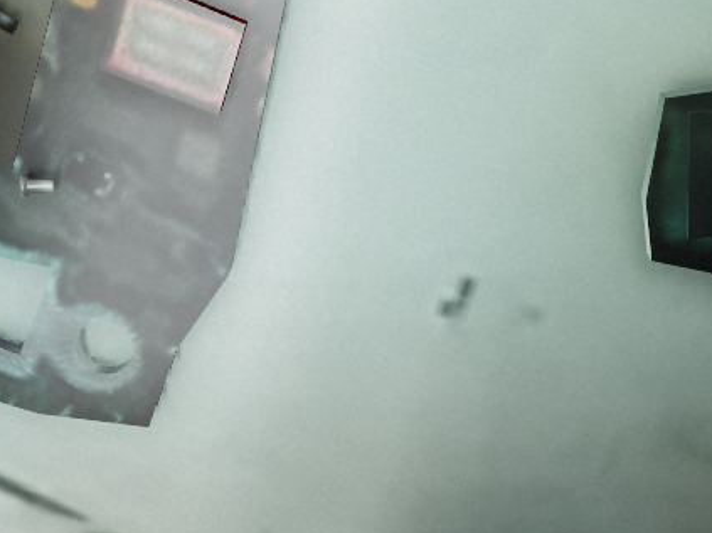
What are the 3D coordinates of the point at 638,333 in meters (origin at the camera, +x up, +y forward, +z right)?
(-0.008, 0.164, 0.033)

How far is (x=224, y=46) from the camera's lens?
151 millimetres

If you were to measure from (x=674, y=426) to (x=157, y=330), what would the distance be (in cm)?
6.1

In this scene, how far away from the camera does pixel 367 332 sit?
16.6 centimetres

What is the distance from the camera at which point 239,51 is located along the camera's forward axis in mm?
153

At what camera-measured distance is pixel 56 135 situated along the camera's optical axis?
0.157 metres

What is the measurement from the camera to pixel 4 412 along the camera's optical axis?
0.560 feet

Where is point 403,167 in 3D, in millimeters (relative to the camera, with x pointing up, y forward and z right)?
(11, 160, 5)

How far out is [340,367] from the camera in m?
0.167

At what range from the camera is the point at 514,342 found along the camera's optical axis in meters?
0.165

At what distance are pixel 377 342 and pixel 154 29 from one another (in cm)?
4.3

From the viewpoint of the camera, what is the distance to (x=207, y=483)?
172mm

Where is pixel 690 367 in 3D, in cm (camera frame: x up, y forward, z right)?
(-1.2, 16.5, 3.9)

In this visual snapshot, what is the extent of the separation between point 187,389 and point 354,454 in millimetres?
21

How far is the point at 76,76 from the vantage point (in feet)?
0.508
